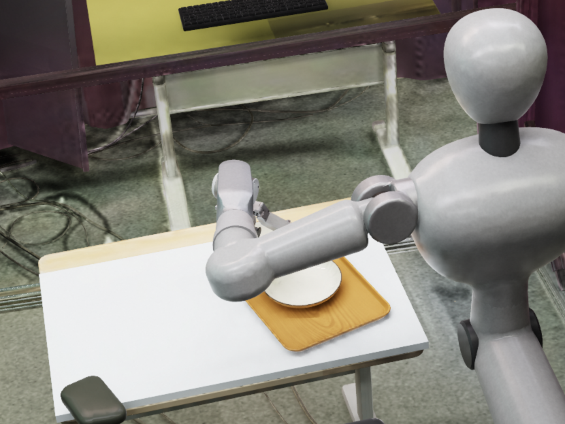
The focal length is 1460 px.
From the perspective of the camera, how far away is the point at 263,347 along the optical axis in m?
3.15

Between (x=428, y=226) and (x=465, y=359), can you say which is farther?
(x=465, y=359)

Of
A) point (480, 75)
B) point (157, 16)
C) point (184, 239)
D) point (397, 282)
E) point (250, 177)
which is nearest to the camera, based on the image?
point (480, 75)

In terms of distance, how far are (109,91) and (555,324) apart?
1838 millimetres

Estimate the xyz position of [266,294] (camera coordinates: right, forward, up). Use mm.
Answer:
(-36, 3253, -183)

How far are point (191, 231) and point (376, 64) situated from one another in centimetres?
142.6

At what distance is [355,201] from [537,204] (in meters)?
0.34

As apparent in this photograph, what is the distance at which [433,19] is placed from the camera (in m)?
4.09

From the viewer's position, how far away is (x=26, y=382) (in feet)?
13.47

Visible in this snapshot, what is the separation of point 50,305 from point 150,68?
946mm

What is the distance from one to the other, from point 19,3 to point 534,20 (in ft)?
5.39

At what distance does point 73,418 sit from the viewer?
304.3cm

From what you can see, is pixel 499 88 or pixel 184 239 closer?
pixel 499 88

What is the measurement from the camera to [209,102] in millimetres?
4744

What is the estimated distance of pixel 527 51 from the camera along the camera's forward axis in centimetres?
258.9

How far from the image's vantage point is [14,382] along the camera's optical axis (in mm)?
4112

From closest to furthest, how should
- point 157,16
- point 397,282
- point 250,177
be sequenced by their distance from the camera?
point 250,177
point 397,282
point 157,16

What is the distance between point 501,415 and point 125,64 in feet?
5.46

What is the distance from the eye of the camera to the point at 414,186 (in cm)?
273.1

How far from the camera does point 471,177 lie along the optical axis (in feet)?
8.83

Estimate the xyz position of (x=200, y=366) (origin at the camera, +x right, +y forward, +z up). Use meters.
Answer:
(-0.175, 3.118, -0.329)

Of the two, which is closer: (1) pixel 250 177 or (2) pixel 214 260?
(2) pixel 214 260

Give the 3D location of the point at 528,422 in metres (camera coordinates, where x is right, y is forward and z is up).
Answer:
(0.471, 2.802, -0.402)
